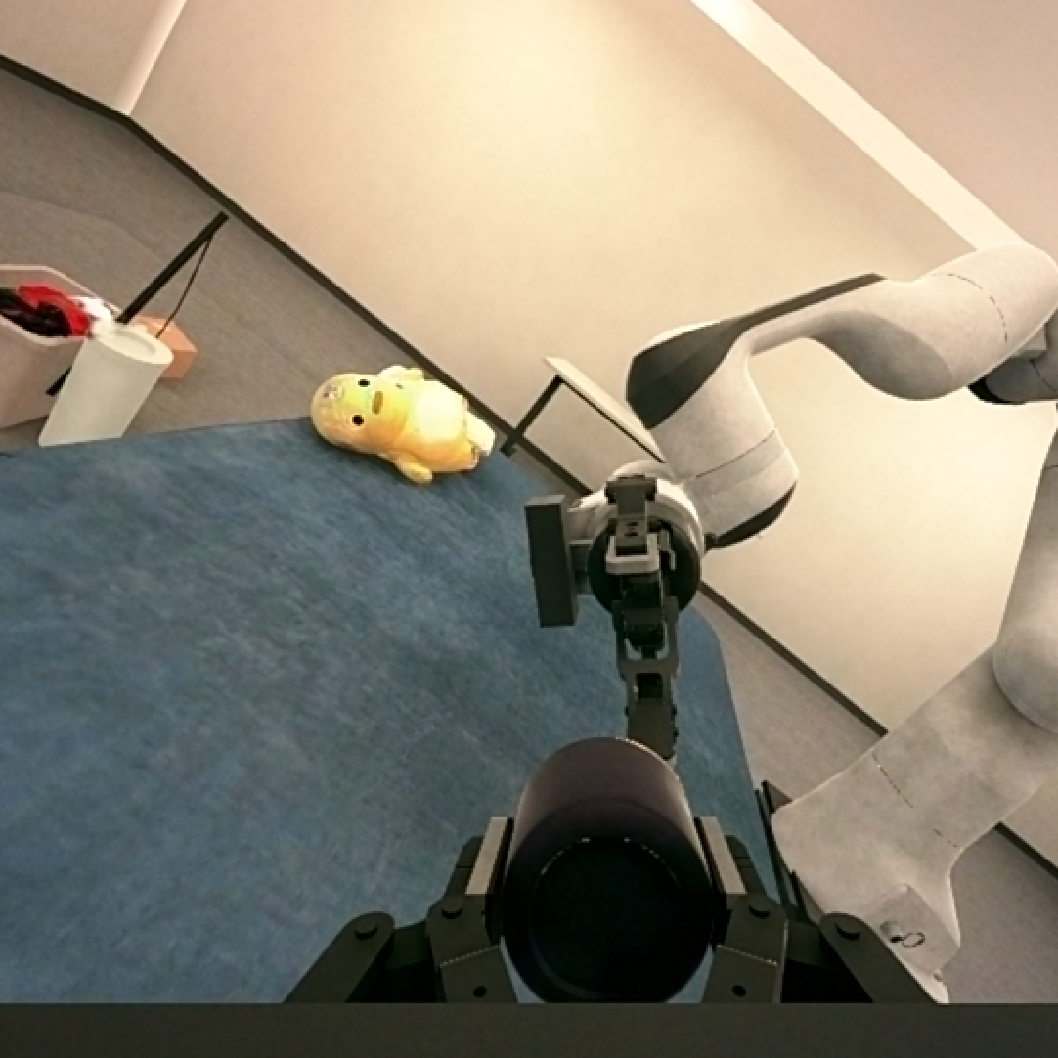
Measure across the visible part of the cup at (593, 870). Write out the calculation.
Real span ≈ 5.4 cm
Opposite edges: (504, 870), (707, 870)
Span in pixels = 707 − 504 = 203 px
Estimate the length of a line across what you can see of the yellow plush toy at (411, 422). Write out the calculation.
Real span ≈ 20.1 cm
Opposite edges: (326, 383), (479, 454)
Span in pixels = √((479 − 326)² + (454 − 383)²) = 169 px
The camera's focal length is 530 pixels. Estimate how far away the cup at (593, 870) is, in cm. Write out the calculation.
Distance from the camera = focal length × real span ÷ span in pixels = 530 × 5.4 ÷ 203 = 14.1 cm
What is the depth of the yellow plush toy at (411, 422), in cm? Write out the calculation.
Distance from the camera = focal length × real span ÷ span in pixels = 530 × 20.1 ÷ 169 = 63.0 cm
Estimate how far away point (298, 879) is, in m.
0.268
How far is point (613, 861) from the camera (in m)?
0.141
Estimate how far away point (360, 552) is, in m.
0.509
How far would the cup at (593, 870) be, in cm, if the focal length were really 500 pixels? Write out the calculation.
Distance from the camera = focal length × real span ÷ span in pixels = 500 × 5.4 ÷ 203 = 13.3 cm
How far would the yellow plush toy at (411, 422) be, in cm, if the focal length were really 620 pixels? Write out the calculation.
Distance from the camera = focal length × real span ÷ span in pixels = 620 × 20.1 ÷ 169 = 73.7 cm
